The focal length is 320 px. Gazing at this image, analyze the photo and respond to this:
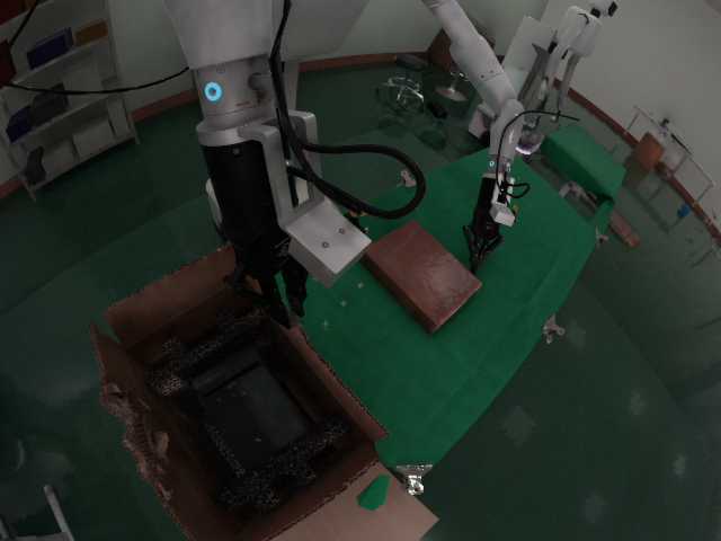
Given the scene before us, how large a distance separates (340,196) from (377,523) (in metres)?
1.111

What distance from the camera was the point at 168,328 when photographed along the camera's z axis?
1.798 feet

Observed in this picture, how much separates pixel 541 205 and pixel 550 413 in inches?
42.67

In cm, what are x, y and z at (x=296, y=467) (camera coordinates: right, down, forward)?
(-11.2, 34.7, 48.0)

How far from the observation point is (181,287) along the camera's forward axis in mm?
499

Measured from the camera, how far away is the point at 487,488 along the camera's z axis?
1.108 meters

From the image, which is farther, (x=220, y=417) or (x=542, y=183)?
(x=542, y=183)

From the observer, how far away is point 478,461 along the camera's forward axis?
117.9 centimetres

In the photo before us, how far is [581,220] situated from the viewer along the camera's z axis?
1.069m

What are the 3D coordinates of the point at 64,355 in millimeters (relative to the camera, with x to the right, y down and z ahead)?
(-1486, 428, 1062)

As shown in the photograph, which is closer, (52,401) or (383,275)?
(383,275)

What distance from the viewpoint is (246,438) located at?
1.780ft

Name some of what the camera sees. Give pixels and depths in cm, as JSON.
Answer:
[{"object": "silver bulldog clip", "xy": [418, 471], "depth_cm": 51.1}, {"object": "brown cardboard box", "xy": [411, 266], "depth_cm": 71.5}]

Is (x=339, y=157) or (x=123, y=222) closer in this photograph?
(x=123, y=222)

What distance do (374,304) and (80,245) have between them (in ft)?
6.226

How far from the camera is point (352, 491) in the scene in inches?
35.32

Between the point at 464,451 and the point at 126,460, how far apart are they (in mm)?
1478

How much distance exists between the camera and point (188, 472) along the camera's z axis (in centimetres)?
40.3
